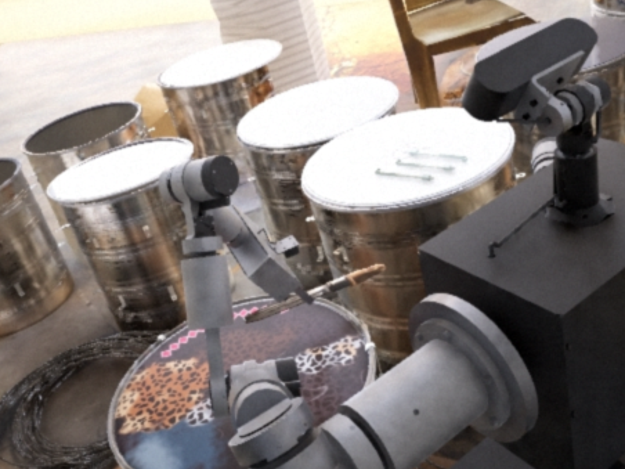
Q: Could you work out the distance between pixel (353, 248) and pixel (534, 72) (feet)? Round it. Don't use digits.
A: three feet
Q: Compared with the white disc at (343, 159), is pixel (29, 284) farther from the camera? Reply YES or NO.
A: YES
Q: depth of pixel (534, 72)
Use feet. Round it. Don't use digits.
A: two feet
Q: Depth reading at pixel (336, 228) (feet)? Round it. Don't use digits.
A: five feet
